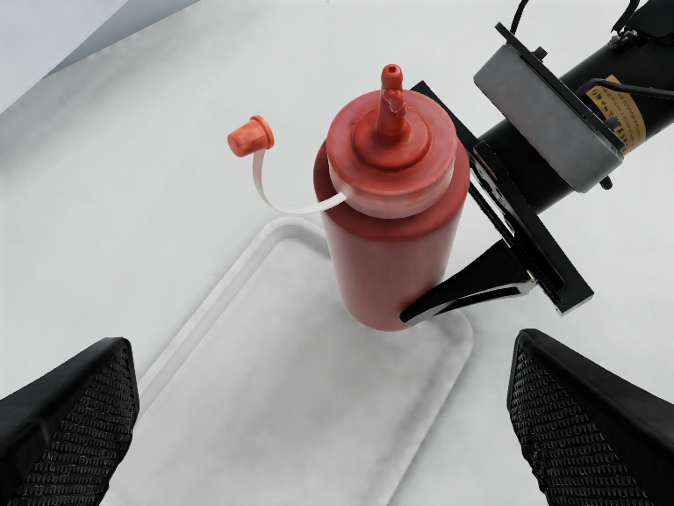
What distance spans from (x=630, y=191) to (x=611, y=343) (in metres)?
0.145

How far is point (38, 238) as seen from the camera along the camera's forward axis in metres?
0.442

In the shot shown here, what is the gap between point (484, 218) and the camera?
1.468 feet

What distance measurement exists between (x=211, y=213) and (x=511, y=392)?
1.207 feet

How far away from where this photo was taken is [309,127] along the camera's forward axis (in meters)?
0.490

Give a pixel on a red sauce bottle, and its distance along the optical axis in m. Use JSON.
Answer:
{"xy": [374, 253], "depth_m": 0.229}

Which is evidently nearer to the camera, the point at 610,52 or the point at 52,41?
the point at 610,52

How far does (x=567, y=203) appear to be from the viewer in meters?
0.453

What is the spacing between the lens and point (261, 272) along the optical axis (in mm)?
424

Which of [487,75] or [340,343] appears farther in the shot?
[340,343]

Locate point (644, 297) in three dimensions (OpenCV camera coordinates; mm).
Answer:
(246, 35, 416)

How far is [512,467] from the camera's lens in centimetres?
36.3

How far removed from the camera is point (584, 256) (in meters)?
0.431

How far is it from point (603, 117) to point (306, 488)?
0.293 metres

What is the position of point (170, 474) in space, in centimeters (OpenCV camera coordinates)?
(-11.5, 15.3, 36.0)

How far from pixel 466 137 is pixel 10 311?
372mm

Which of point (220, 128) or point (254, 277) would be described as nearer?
point (254, 277)

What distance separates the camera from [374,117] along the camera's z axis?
20.9 centimetres
